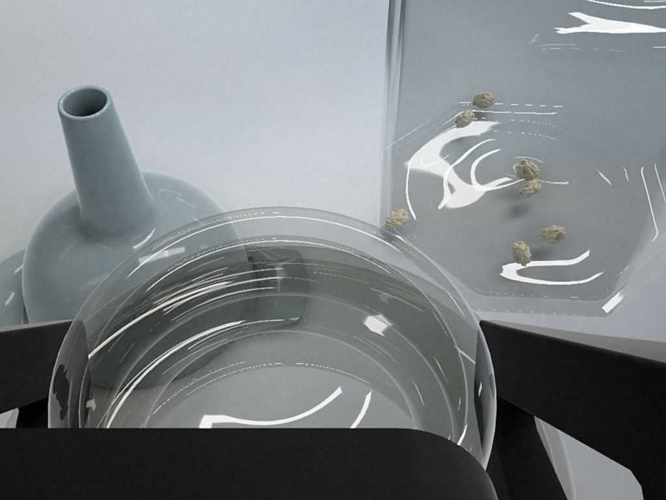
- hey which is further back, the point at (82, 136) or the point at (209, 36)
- the point at (209, 36)
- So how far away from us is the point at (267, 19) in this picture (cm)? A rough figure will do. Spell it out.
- thirty-nine centimetres
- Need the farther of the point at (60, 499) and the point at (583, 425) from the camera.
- the point at (583, 425)
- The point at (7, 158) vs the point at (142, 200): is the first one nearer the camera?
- nope
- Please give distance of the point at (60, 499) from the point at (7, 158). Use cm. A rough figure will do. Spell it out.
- thirty-two centimetres
